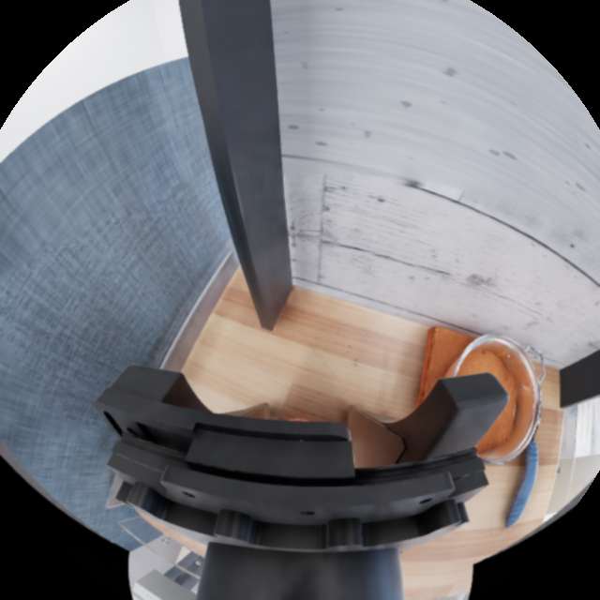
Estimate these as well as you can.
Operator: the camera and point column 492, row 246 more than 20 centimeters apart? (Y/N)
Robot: N
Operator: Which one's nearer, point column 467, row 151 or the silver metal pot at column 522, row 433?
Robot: Point column 467, row 151
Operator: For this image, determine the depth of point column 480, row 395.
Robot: 4.2 centimeters
